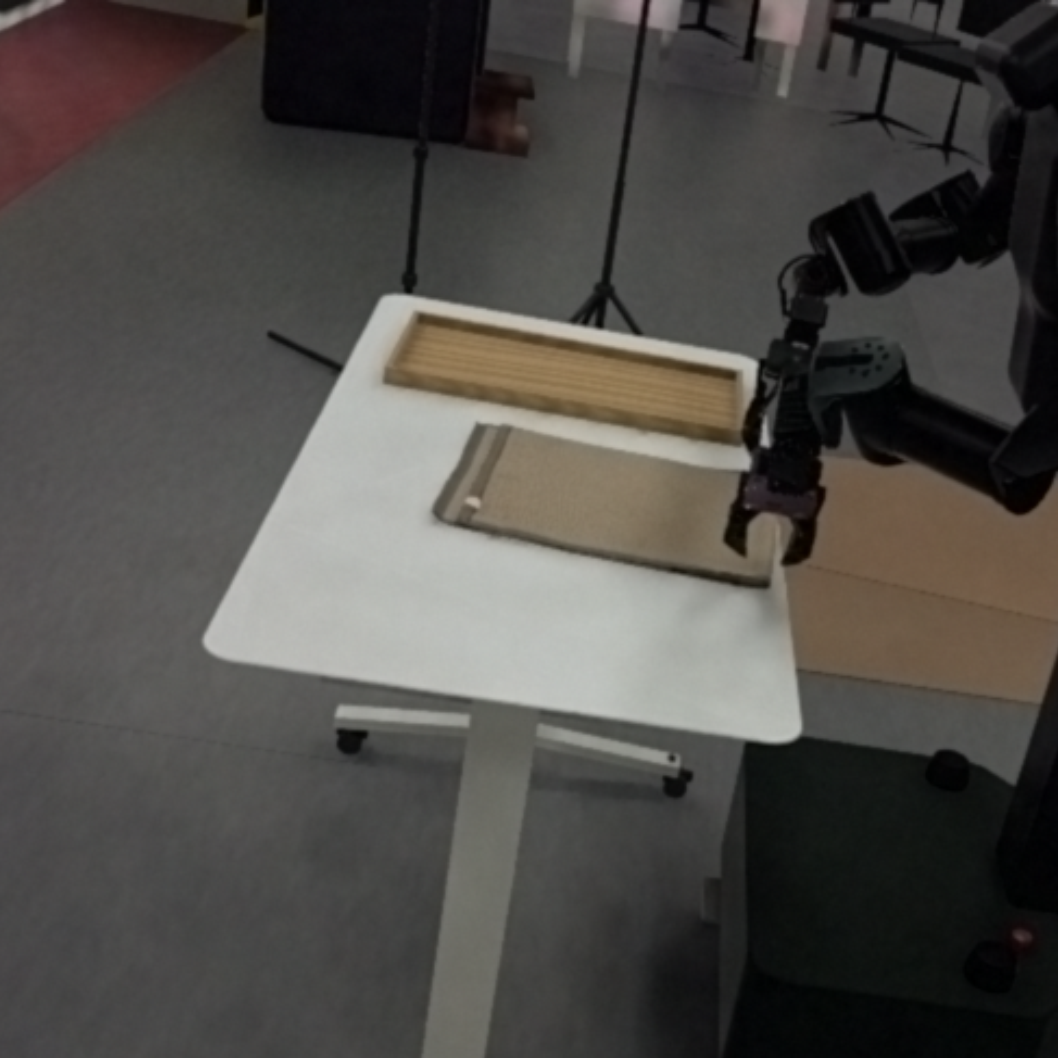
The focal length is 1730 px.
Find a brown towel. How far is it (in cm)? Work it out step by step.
Pixel: (496, 479)
Opposite edges: (454, 470), (775, 536)
Size in pixels = √((775 - 454)² + (536 - 470)²) = 328 px
Physical size ≈ 40.7 cm
Depth = focal length × physical size / size in pixels = 1730 × 40.7 / 328 = 214.7 cm
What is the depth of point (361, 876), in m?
2.692
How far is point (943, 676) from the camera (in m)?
3.626
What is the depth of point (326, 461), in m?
2.108
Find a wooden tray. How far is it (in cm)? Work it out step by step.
Pixel: (507, 396)
Opposite edges: (384, 374), (738, 437)
Size in pixels = √((738 - 384)² + (437 - 374)²) = 360 px
Physical size ≈ 49.1 cm
Depth = focal length × physical size / size in pixels = 1730 × 49.1 / 360 = 236.0 cm
